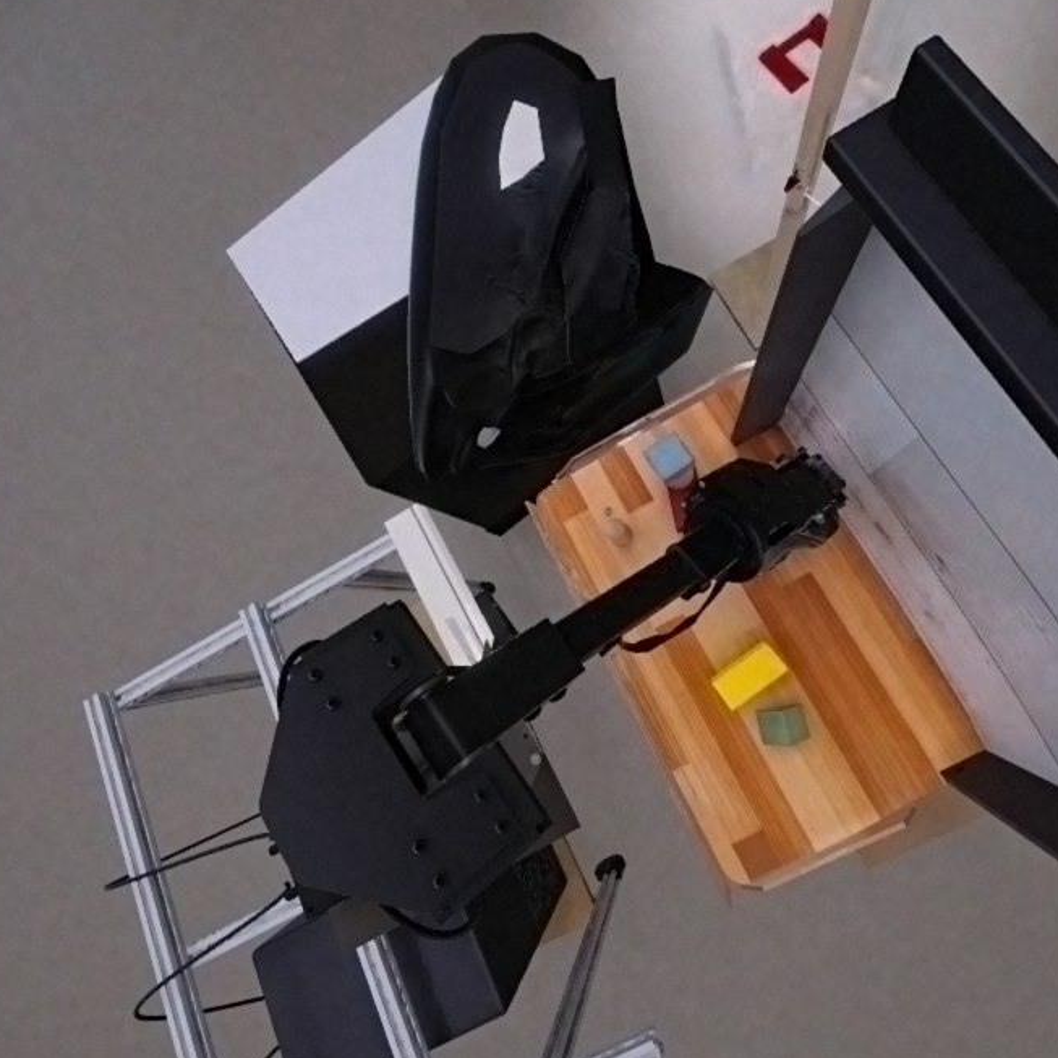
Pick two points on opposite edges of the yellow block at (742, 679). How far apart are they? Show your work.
Real size ≈ 6.0 cm
Endpoints: (721, 695), (777, 654)
Apparent size = √((777 - 721)² + (695 - 654)²) = 69 px
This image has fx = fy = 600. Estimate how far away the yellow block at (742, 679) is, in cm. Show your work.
Distance = focal length · real size / apparent size = 600 · 6.0 / 69 = 52.2 cm
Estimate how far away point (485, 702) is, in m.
0.231
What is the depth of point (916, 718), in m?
0.509
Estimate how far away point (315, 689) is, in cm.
21.0
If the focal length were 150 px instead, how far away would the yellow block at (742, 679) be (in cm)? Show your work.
Distance = focal length · real size / apparent size = 150 · 6.0 / 69 = 13.0 cm
